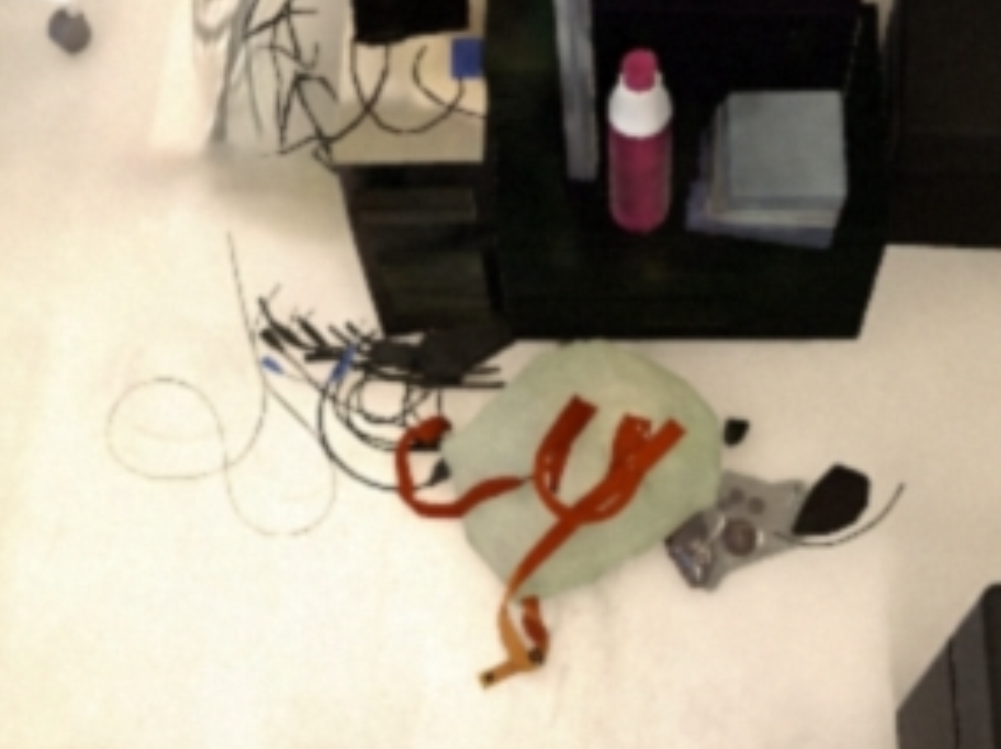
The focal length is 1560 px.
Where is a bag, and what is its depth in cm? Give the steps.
Pixel: (575, 418)
Edges: (473, 549), (713, 409)
Apparent span = sqrt((713 - 473)^2 + (549 - 409)^2) = 278 px
True span: about 40.4 cm
Depth = focal length * true span / apparent span = 1560 * 40.4 / 278 = 226.7 cm
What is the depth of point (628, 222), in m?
2.037
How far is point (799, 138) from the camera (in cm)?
195.6
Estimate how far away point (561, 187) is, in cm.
210.0
